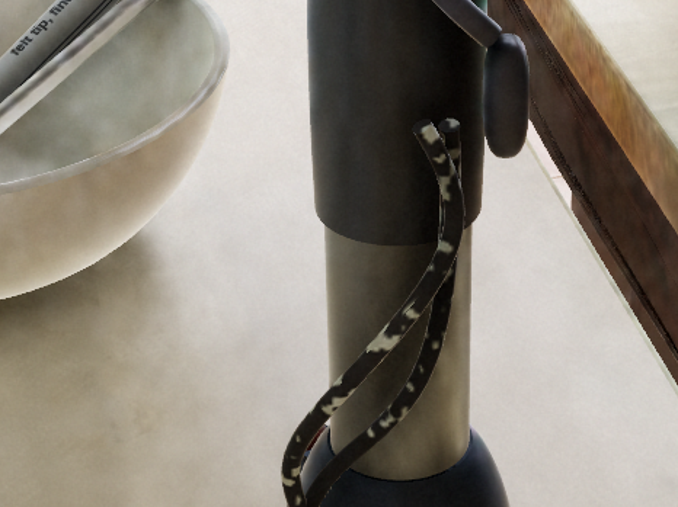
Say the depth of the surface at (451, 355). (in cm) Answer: 32.9
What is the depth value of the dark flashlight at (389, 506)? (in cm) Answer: 33.7
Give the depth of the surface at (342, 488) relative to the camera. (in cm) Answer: 34.0
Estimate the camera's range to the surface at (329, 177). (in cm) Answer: 31.2
